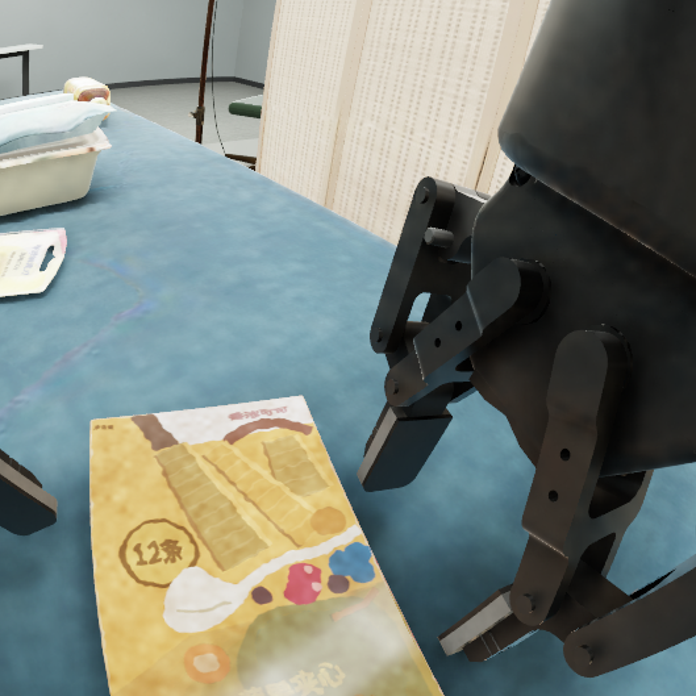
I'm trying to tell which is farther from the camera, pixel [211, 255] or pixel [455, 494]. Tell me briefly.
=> pixel [211, 255]
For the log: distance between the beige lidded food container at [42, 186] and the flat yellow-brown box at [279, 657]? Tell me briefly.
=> About 39.8 centimeters apart.
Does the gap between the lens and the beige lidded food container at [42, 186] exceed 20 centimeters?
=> yes
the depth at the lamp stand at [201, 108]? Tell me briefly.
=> Looks like 116.6 centimeters.
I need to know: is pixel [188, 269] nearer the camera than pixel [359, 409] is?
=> no
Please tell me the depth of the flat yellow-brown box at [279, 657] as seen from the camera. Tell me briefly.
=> 10.8 centimeters from the camera.
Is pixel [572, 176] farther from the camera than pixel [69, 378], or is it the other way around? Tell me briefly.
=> Pixel [69, 378], I'd say.
